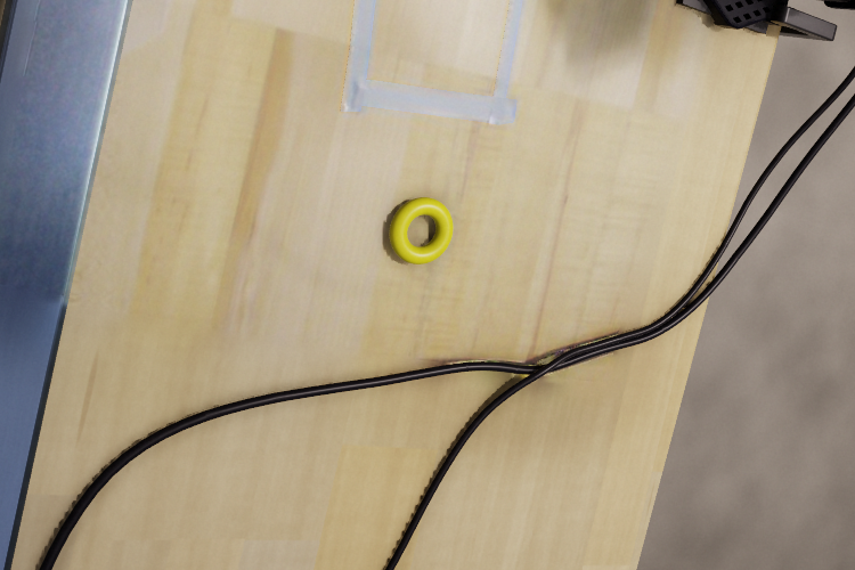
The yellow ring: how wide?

0.040 m

